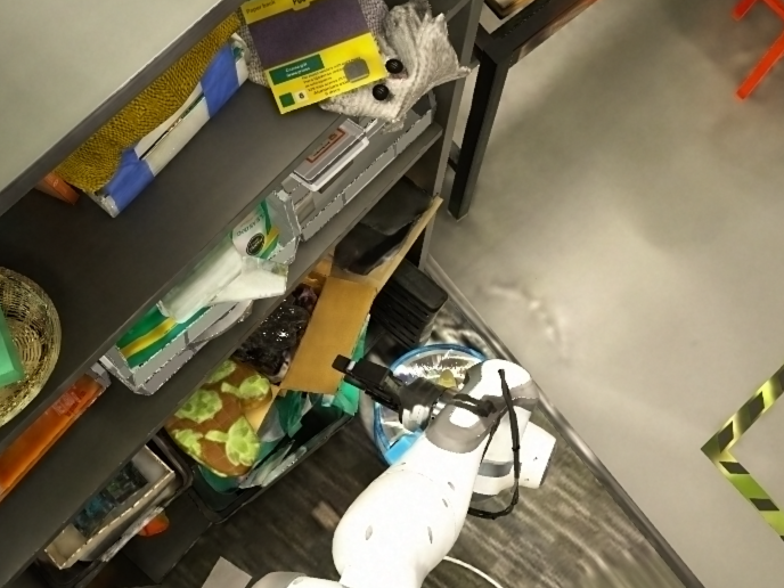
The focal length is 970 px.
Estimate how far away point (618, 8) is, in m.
2.856
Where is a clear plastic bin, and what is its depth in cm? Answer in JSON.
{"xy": [166, 353], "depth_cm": 115.8}
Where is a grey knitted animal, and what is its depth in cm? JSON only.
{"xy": [398, 34], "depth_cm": 101.7}
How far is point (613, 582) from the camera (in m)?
2.355
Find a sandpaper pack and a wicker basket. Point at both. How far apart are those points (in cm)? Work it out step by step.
Sandpaper pack: pixel (310, 58), depth ~ 102.3 cm
Wicker basket: pixel (50, 328), depth ~ 88.3 cm
Offset in the image plane ~ 34.3 cm
Depth offset = 102.3 - 88.3 = 14.0 cm
Distance = sqrt(offset in the image plane**2 + depth offset**2) = sqrt(34.3**2 + 14.0**2) = 37.0 cm
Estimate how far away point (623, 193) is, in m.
2.676
